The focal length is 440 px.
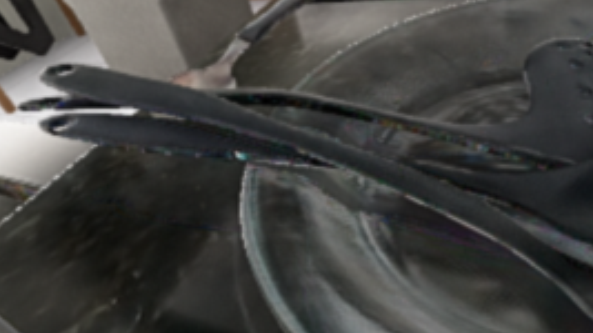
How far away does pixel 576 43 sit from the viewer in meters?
0.181

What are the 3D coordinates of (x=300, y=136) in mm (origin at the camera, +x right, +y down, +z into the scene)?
(3, -11, 148)

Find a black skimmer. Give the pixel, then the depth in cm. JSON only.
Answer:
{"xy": [569, 114], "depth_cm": 16.4}

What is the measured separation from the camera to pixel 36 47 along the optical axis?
0.955ft

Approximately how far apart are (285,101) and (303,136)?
0.105 feet

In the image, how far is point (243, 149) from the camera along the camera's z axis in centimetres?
15.7

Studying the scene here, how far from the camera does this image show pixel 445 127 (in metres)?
0.169

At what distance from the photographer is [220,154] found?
6.24 inches

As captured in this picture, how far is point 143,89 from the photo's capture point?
0.179 m

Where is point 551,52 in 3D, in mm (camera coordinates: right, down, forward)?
(113, -51, 184)

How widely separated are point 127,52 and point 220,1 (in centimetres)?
14.0

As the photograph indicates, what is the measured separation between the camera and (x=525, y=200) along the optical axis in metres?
0.133

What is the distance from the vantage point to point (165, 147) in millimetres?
164
